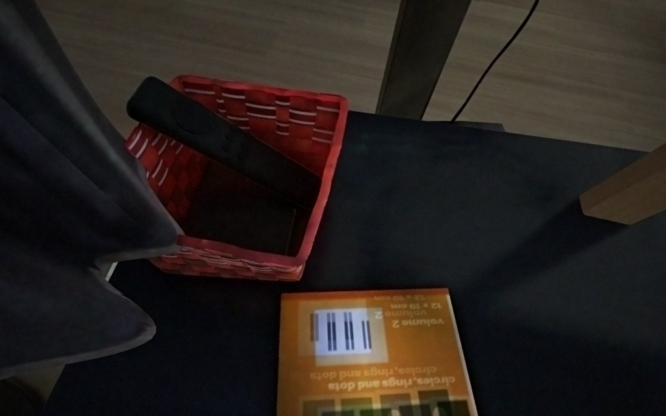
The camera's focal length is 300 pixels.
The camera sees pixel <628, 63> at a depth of 112.7 cm.
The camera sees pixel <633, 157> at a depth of 32.9 cm.
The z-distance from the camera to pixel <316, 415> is 19.0 cm.
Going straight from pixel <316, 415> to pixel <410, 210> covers 17.7 cm.
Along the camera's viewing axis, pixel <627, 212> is 27.1 cm out.
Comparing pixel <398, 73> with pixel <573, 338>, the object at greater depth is pixel <398, 73>.
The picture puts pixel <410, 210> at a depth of 27.7 cm.
